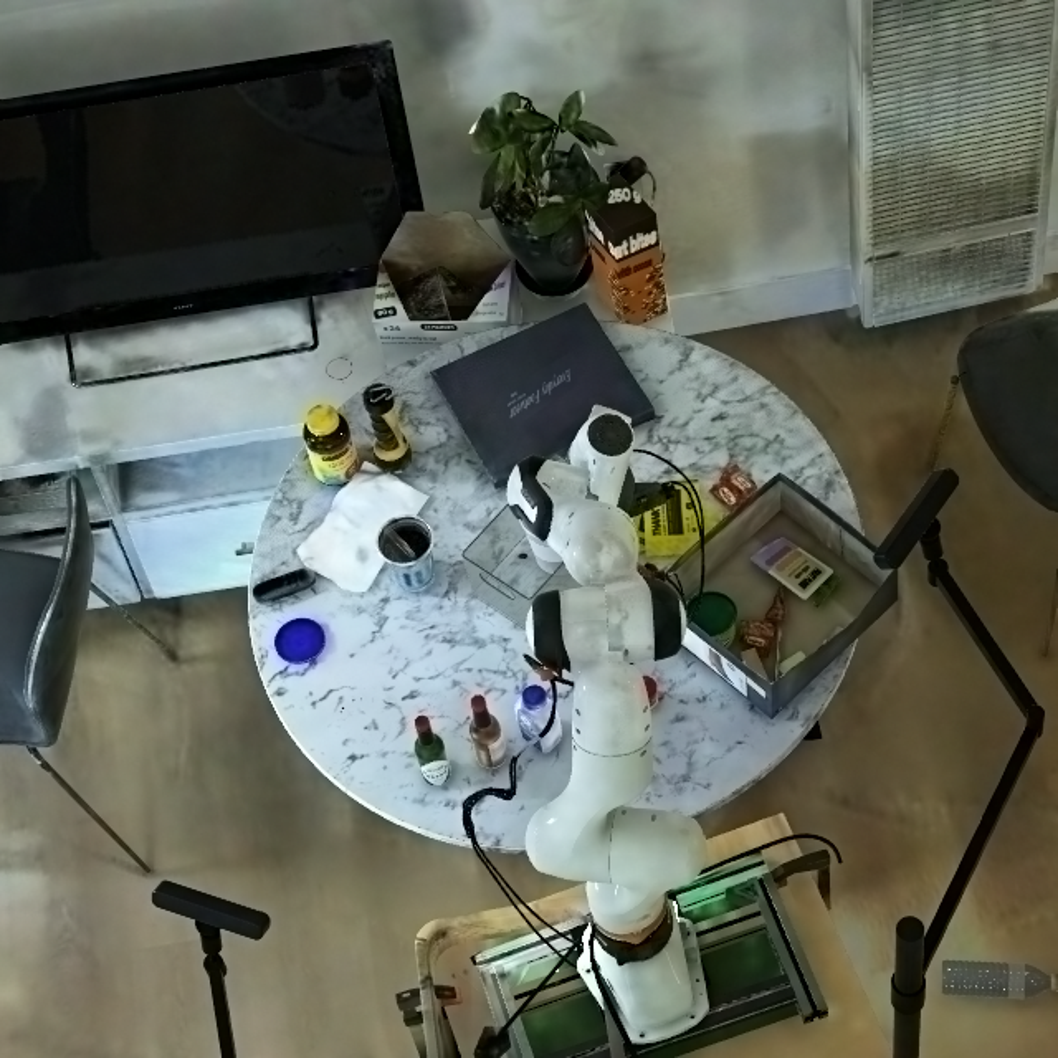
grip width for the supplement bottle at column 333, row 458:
0.08 metres
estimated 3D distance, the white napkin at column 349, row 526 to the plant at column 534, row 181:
0.76 metres
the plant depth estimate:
4.94 metres
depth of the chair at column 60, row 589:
4.61 metres
